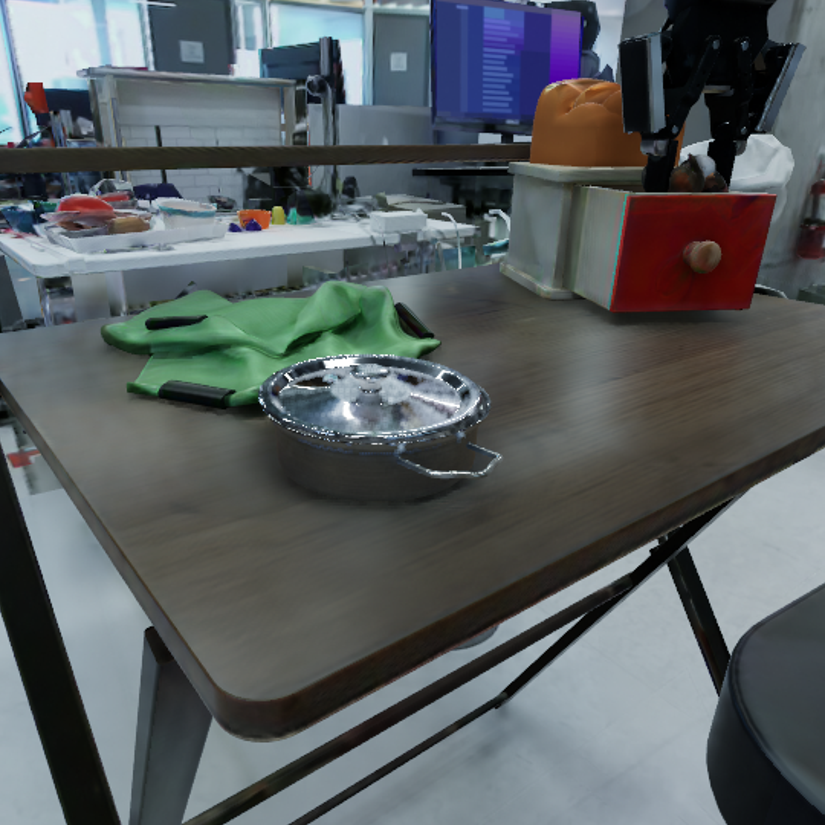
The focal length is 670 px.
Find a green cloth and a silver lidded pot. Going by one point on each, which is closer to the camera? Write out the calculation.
Green cloth: at (190, 341), depth ≈ 43.3 cm
Silver lidded pot: at (309, 393), depth ≈ 29.9 cm
Compare the depths: 29.9 < 43.3
Closer: silver lidded pot
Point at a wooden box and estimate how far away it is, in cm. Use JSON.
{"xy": [630, 251], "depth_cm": 50.3}
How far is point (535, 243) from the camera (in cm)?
64.5
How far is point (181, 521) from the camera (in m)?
0.261
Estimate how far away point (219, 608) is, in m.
0.212
